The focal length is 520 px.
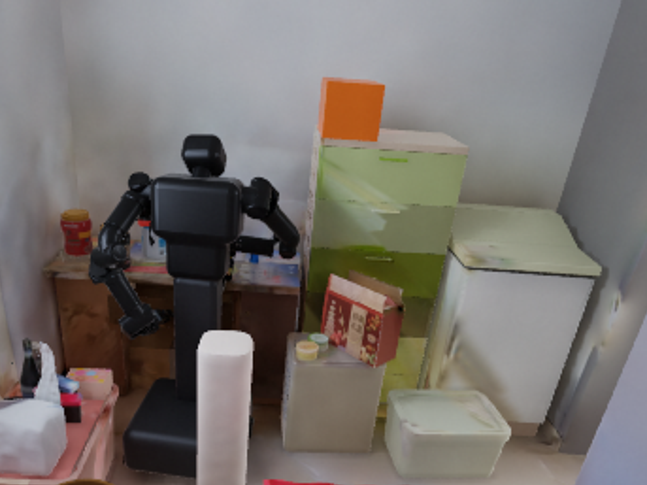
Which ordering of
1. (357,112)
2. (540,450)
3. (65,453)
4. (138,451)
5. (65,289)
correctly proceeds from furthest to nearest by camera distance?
1. (540,450)
2. (65,289)
3. (357,112)
4. (138,451)
5. (65,453)

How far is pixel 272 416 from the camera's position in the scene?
2.53 meters

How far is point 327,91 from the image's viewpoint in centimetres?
214.7

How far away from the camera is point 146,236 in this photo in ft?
8.14

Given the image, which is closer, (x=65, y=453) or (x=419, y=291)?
(x=65, y=453)

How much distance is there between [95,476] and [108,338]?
76.7cm

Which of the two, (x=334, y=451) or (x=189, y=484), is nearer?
(x=189, y=484)

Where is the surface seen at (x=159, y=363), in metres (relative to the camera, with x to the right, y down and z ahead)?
(-0.847, 0.619, 2.571)

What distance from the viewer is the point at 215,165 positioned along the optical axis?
197.7 cm

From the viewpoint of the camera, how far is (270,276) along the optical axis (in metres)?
2.46

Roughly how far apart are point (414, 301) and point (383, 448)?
2.330 feet

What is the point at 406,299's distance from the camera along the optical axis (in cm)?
251.1

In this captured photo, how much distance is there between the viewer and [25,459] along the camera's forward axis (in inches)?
59.51

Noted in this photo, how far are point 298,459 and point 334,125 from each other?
144.0cm

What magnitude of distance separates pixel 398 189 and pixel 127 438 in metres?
1.52

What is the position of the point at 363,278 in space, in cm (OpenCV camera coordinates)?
(16.8, 16.5, 233.7)

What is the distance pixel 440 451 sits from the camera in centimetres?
219.1
